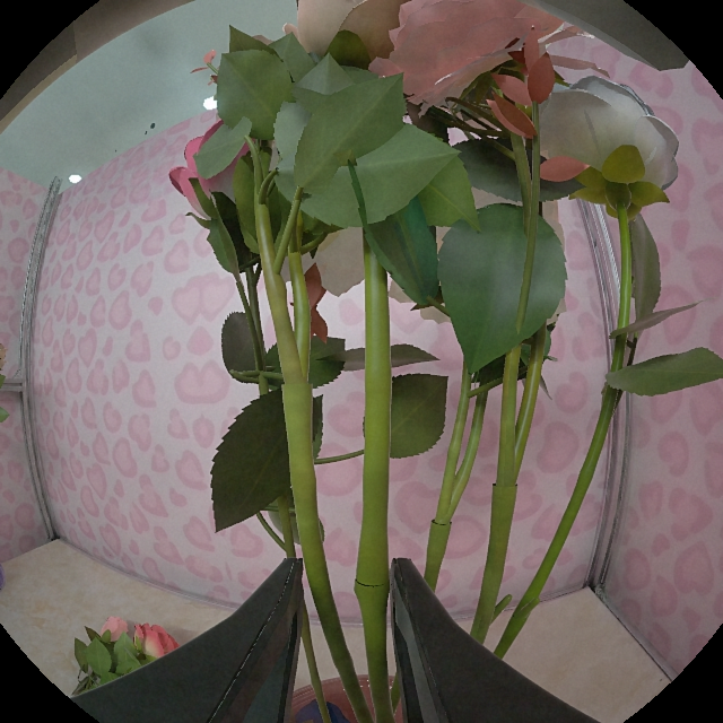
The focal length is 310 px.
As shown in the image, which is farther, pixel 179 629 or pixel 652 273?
pixel 179 629

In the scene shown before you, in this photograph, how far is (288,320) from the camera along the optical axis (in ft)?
0.23

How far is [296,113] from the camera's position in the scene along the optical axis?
6.8cm

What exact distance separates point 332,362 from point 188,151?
11.7 centimetres

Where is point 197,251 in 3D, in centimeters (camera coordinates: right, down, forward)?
(-26.4, -17.7, 42.4)

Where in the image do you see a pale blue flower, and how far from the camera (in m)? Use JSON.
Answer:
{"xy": [615, 133], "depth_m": 0.064}

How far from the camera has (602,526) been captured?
0.32 metres

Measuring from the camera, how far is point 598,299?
13.62 inches

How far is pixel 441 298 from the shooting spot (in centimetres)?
11.8

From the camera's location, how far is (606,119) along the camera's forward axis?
63 millimetres

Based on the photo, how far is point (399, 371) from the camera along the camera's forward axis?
1.235 feet

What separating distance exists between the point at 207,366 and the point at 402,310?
28.5 cm

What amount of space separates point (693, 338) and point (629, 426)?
15.7 centimetres

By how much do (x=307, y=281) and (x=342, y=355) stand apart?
0.137ft

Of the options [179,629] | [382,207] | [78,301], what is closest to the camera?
[382,207]

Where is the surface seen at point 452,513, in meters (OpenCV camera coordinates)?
(0.031, 0.052, 0.093)

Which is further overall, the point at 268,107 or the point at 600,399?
the point at 600,399

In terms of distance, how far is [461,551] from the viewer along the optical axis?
0.35m
